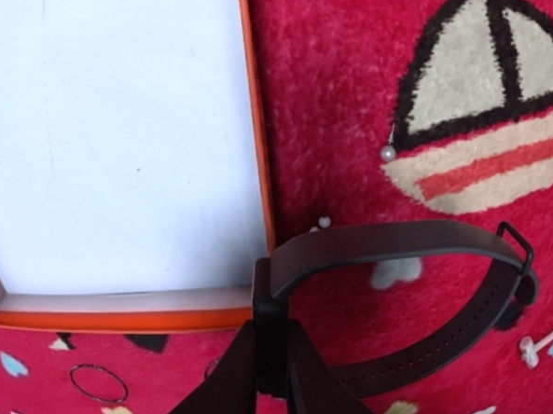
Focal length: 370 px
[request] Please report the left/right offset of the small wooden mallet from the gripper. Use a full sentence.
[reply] Relative to the jaws, the side-to-side position of the small wooden mallet is 0.202 metres right.
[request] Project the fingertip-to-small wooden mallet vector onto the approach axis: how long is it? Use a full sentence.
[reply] The approach-axis offset between the TCP and the small wooden mallet is 0.075 metres.
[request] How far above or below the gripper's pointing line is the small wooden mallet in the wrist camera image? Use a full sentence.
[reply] Viewed through the wrist-mounted camera, the small wooden mallet is displaced vertically from the gripper's boresight by 0.105 metres down.
